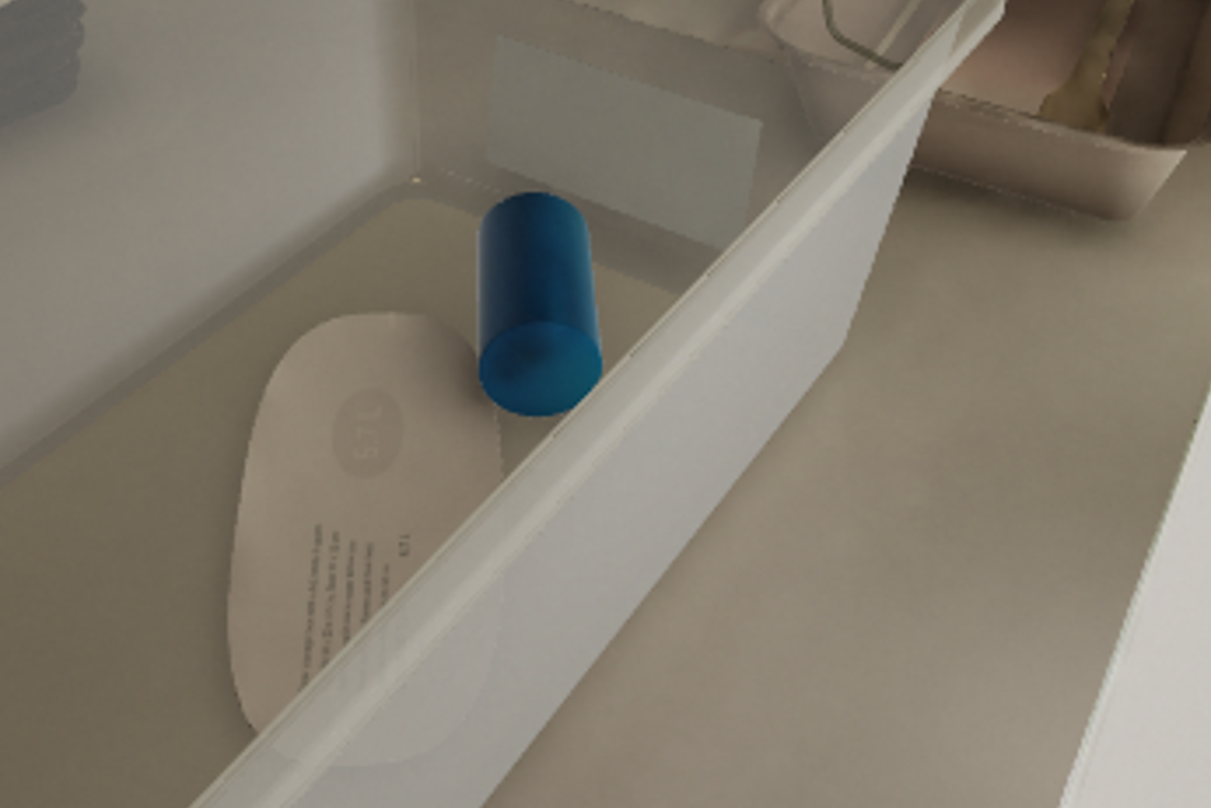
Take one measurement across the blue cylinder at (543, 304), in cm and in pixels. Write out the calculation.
Actual span ≈ 3.1 cm
Edge pixels: (476, 304), (594, 304)
Span in pixels = 594 − 476 = 118 px
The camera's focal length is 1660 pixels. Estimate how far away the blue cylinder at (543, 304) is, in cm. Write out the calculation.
Distance = focal length × actual span ÷ span in pixels = 1660 × 3.1 ÷ 118 = 43.6 cm
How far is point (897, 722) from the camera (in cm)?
36.4
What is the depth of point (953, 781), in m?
0.352
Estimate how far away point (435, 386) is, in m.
0.437
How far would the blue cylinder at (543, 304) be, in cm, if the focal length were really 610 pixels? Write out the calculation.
Distance = focal length × actual span ÷ span in pixels = 610 × 3.1 ÷ 118 = 16.0 cm
